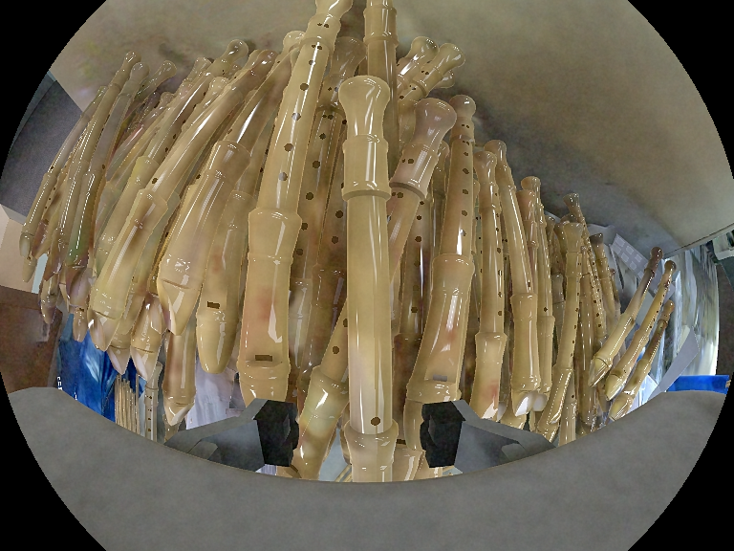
how far ahead of the gripper tips is the cream recorder located at (365, 389) along its axis
(Unit: centimeters)
3.4 centimetres.
How far must the end effector travel sideways and vertically to aim directly at pixel (467, 85) in centimeters?
Right: 12.2 centimetres, then up: 27.0 centimetres.
how far do I still have to push forward to be even with pixel (566, 221)
(Unit: centimeters)
21.4 centimetres.
